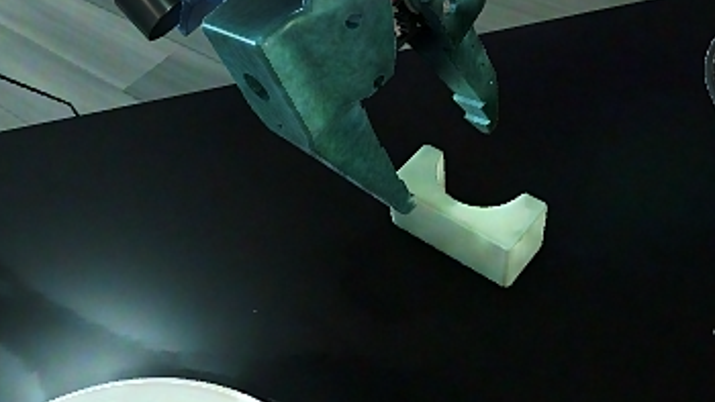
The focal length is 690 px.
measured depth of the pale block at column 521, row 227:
27 centimeters.
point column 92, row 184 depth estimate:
35 centimeters.
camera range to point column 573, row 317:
27 centimeters.
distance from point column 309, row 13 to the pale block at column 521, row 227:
14 centimeters.
